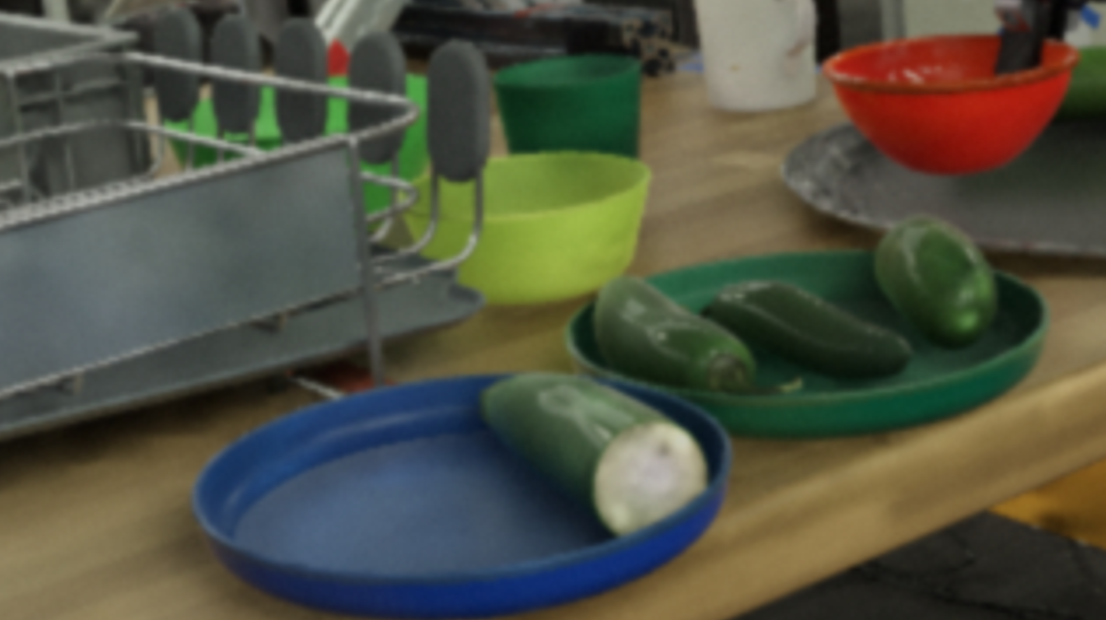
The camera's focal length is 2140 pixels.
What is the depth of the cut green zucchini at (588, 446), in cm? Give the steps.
True size ~ 4.0 cm
Edge pixels: (556, 489), (627, 396)
Size in the image = sqrt((627 - 556)**2 + (489 - 396)**2) = 117 px
Distance = focal length * true size / size in the image = 2140 * 4.0 / 117 = 73.2 cm
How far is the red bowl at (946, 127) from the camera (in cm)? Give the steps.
True size ~ 9.5 cm
Edge pixels: (840, 105), (1060, 105)
Size in the image = 1060 - 840 = 220 px
Distance = focal length * true size / size in the image = 2140 * 9.5 / 220 = 92.4 cm
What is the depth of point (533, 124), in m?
1.064
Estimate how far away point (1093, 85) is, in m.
1.143
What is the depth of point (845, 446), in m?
0.764
